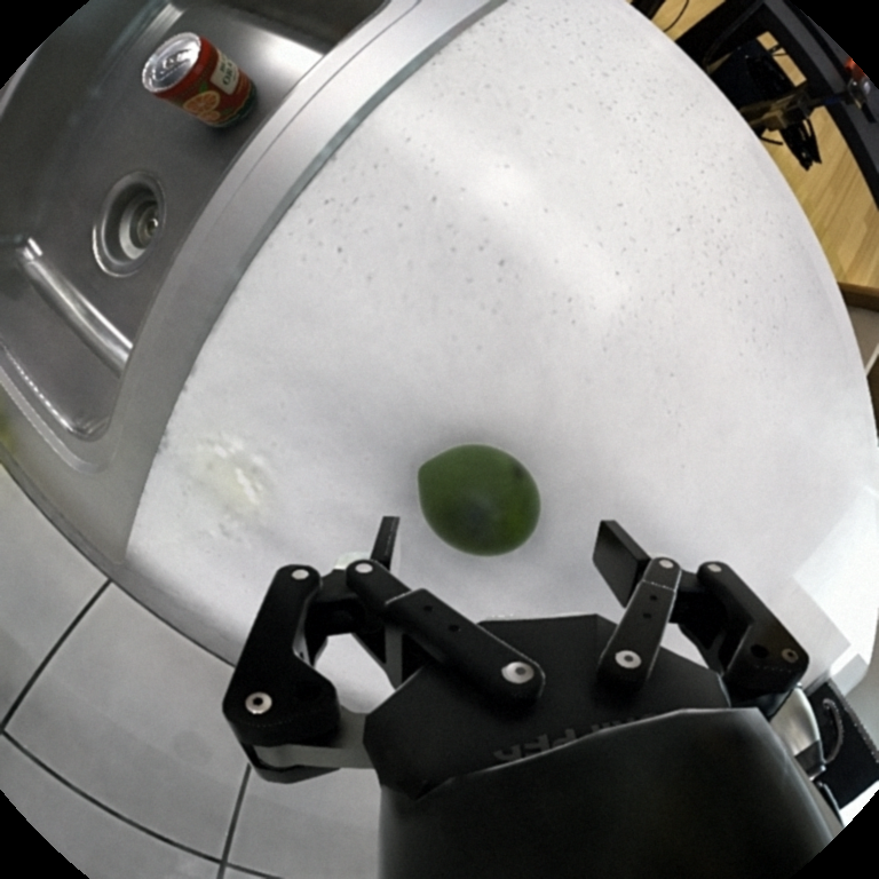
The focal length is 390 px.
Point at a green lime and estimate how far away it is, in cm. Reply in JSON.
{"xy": [481, 501], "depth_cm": 17.1}
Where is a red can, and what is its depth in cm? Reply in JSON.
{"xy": [184, 84], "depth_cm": 14.6}
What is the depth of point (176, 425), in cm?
21.3
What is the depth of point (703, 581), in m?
0.102
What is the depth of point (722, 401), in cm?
20.9
